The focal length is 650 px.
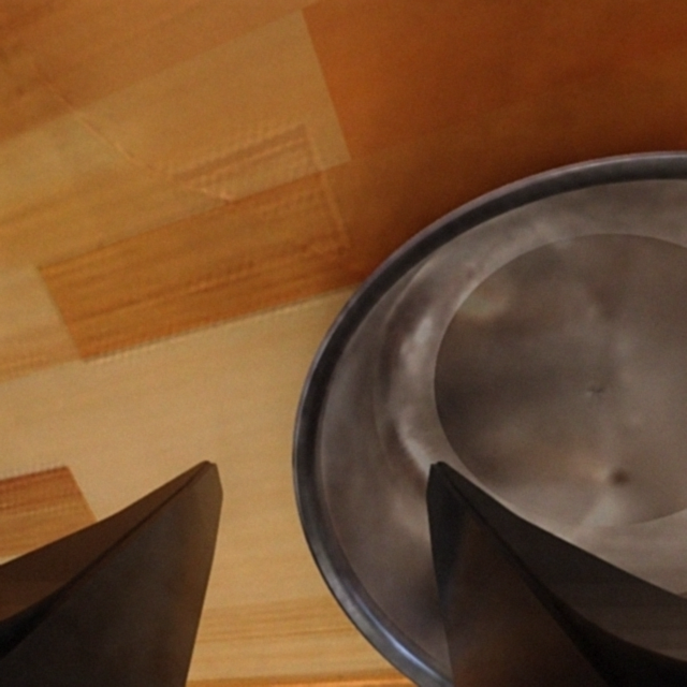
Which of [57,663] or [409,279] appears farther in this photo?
[409,279]

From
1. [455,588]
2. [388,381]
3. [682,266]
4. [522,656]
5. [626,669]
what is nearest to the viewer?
[626,669]

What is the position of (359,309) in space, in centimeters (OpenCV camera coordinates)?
(0.3, -0.6, 10.6)

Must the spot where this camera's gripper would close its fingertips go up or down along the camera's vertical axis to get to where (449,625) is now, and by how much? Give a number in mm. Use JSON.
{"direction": "down", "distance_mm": 21}

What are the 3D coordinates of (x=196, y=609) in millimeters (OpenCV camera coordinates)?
(-25, 46, 112)

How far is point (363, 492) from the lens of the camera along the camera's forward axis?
0.475ft

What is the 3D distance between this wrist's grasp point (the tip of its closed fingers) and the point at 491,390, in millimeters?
49

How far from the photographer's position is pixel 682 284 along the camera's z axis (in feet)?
0.44

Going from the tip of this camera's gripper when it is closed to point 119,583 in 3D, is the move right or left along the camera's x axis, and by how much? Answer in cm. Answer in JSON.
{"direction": "left", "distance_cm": 2.2}

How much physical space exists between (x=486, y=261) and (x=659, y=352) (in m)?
0.04

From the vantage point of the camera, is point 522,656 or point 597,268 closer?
point 522,656

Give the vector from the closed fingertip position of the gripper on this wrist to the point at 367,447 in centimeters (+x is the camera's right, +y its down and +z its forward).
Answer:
(0.9, -0.3, 2.0)

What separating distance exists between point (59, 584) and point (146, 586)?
22mm

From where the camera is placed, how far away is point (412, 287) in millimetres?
142

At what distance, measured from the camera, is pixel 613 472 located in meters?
0.15

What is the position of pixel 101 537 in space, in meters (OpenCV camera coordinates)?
(-0.030, 0.024, 0.079)

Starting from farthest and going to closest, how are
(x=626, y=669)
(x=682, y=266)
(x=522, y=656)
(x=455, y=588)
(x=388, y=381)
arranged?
(x=388, y=381) > (x=682, y=266) > (x=455, y=588) > (x=522, y=656) > (x=626, y=669)

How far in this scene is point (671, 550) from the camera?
0.513 feet

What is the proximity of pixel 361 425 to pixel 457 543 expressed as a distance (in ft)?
0.16

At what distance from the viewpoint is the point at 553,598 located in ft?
0.20

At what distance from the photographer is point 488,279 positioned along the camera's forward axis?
14.4cm

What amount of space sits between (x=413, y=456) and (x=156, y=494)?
0.258ft

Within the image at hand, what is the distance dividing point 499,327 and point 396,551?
56 millimetres

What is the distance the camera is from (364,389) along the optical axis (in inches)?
5.70

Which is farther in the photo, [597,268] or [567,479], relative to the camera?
[567,479]

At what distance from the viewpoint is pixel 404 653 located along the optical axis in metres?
0.13

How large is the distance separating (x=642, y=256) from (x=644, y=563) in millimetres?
76
